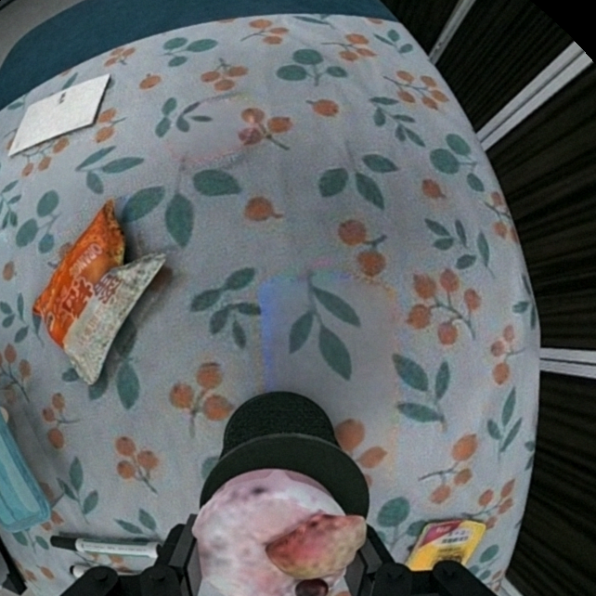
Q1. Looking at the image, is the black capped marker at 151,549 situated on the gripper's left or right? Answer in a sentence.
A1. To bring the tool in line with the black capped marker at 151,549, nudge it left.

Q2. Point the gripper at the black capped marker at 151,549: going by the camera picture, up or down? Answer in a sentence.
A2. In the camera picture, the vertical way to aim at the black capped marker at 151,549 is down.

Q3. In tool terms, how much left/right and up/down until the tool tip points at the clear plastic box at 15,414 (centimetres)? Answer in a sentence.
A3. Lining the jaws up with the clear plastic box at 15,414 requires a translation of 24.5 centimeters left and 1.1 centimeters up.

Q4. how far in front of the tool tip is the black capped marker at 151,549, along the approach
Answer in centimetres. Answer in a sentence.
A4. The approach-axis offset between the TCP and the black capped marker at 151,549 is 10.3 centimeters.

Q5. how far is the clear plastic box at 15,414 in front of gripper along the direction its pointing
Answer in centimetres. Answer in a sentence.
A5. Ignoring sideways offset, the clear plastic box at 15,414 is ahead of the fingertips along the gripper's axis by 9.9 centimeters.

